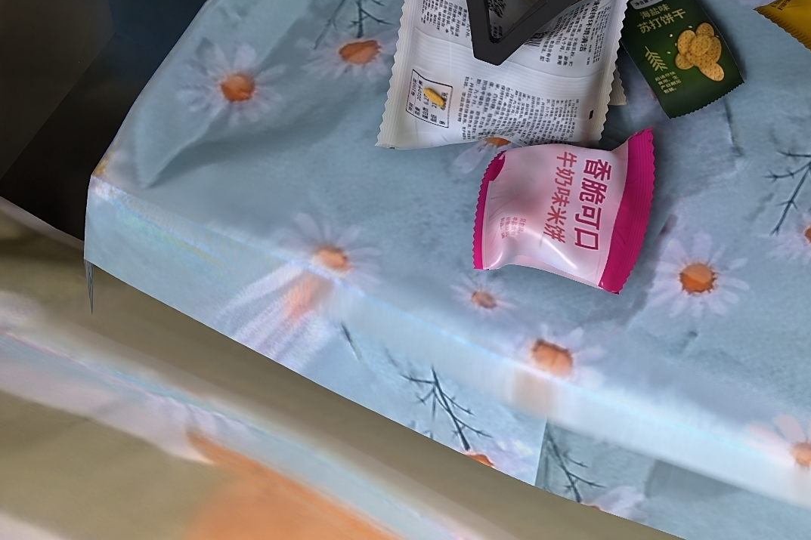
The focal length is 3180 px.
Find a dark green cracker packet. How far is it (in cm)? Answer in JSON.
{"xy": [651, 31], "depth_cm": 179.1}
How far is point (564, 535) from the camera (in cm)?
178.1
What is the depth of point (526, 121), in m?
1.704
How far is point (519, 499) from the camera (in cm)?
179.3
